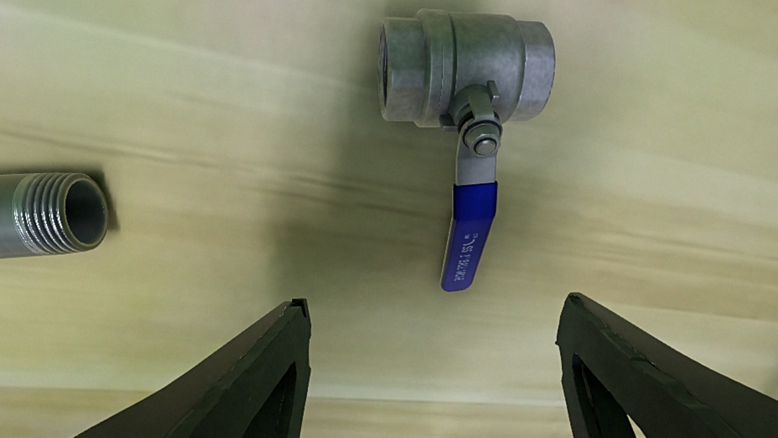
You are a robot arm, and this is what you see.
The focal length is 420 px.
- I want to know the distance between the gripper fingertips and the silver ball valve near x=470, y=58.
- approximately 9.4 centimetres
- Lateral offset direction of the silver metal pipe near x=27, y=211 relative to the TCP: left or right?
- left
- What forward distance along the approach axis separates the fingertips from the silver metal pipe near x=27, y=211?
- approximately 5.7 centimetres
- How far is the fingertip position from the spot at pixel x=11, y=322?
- approximately 21.5 centimetres
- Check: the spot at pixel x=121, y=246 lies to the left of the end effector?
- yes
